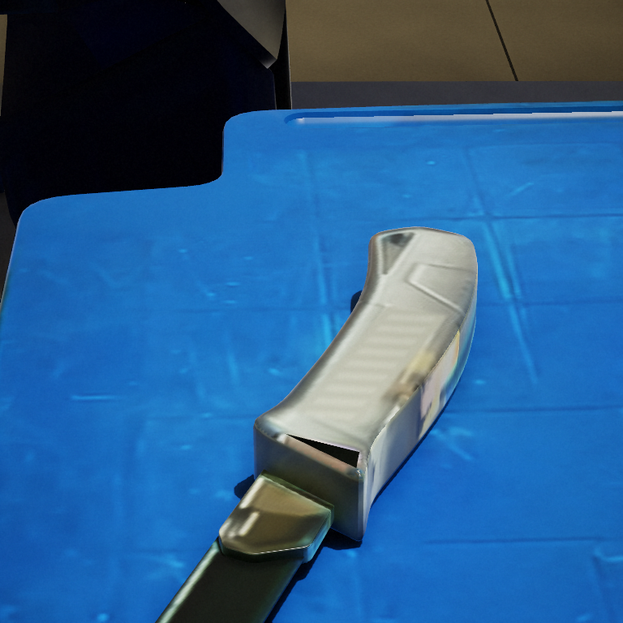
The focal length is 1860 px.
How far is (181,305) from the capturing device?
51.0 cm

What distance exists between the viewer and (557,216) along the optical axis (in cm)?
56.3

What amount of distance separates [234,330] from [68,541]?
105mm

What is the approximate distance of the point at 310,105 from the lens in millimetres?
1862

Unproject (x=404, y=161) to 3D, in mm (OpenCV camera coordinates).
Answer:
(30, -48, 601)

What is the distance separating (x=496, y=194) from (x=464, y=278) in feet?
0.33

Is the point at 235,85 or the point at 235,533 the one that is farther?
the point at 235,85

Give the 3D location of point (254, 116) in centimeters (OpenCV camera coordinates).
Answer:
(-2.0, -6.7, 63.8)

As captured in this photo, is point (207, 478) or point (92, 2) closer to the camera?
point (207, 478)

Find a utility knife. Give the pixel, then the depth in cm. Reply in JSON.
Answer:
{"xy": [430, 337], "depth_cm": 45.3}

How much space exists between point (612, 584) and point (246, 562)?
3.06 inches

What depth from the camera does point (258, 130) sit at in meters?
0.63

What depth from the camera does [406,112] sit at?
2.109 ft

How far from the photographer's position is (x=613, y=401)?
0.46 metres

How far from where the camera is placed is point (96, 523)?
0.41 meters

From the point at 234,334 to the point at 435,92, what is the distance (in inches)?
56.21

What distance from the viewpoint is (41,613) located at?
1.263ft

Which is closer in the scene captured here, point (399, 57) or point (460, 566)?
point (460, 566)
